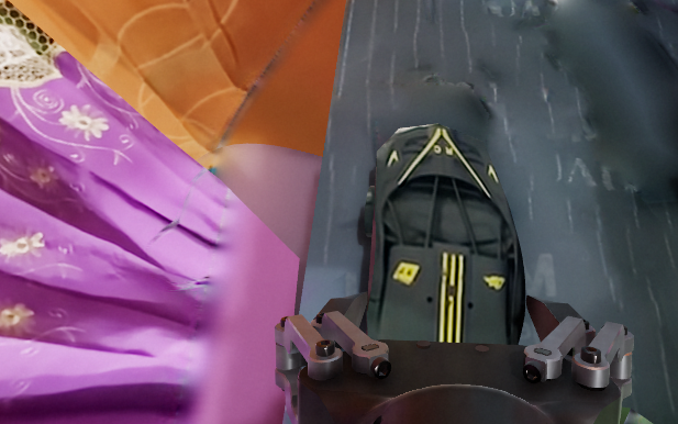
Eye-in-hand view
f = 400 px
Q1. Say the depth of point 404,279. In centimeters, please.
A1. 20.8

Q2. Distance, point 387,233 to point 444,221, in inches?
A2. 1.3

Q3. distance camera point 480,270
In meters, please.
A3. 0.197

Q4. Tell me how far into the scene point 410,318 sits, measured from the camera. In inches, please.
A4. 7.9

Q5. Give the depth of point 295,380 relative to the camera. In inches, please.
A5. 6.1

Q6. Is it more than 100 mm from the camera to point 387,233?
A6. Yes

